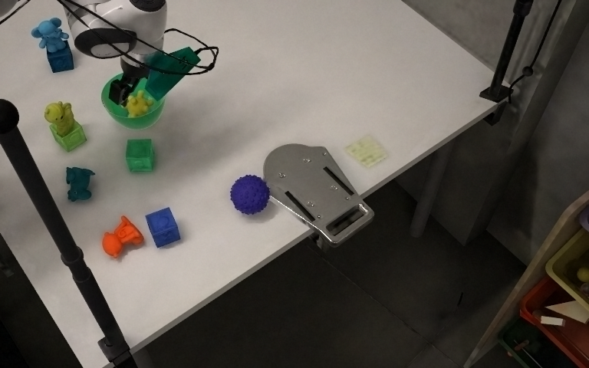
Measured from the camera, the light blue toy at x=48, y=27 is 1.59m away.
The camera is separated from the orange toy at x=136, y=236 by 1.37m.
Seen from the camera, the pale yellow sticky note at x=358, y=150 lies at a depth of 1.56m.
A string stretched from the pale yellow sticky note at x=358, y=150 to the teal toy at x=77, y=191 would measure 0.65m.
